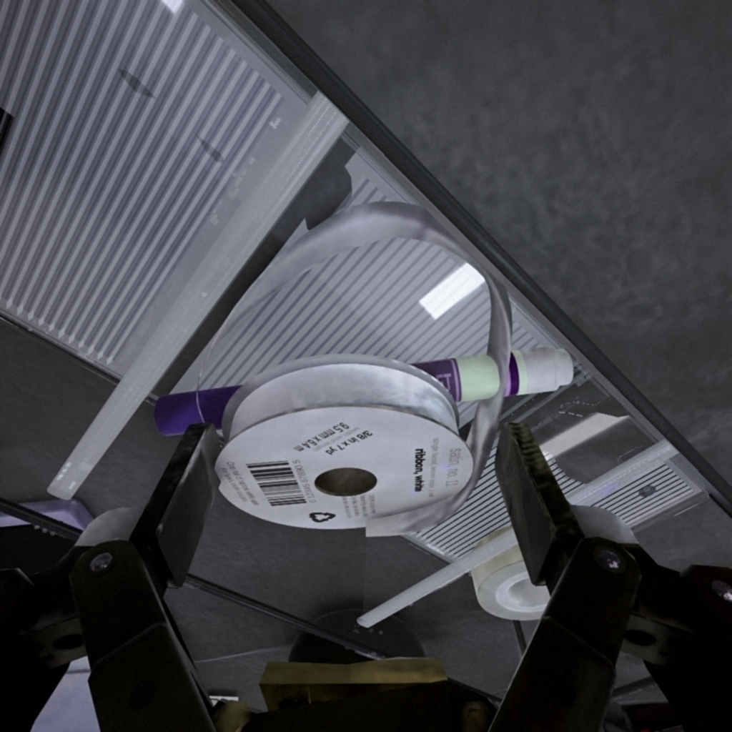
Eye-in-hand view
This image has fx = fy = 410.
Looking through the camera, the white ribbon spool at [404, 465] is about 13 cm away.
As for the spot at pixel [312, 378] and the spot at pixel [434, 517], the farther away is the spot at pixel [434, 517].
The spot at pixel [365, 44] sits 10 cm from the camera.
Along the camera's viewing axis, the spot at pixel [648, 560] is 9 cm out.
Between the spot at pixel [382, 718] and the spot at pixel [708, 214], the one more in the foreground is the spot at pixel [382, 718].
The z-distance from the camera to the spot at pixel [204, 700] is 7 cm.
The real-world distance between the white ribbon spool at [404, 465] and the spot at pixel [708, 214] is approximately 12 cm.
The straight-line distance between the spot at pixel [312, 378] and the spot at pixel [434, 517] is 7 cm.
